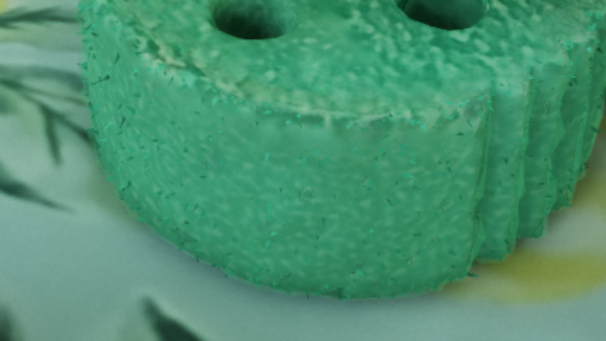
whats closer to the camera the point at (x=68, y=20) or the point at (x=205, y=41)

point at (x=205, y=41)

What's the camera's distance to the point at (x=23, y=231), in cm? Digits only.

25.4

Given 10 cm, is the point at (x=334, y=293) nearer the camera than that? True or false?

false

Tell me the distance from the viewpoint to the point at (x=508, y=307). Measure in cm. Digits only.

25.1

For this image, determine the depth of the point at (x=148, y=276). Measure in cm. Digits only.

24.8

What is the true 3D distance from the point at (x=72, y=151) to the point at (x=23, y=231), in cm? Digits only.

2.3

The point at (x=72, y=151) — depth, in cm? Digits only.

27.1

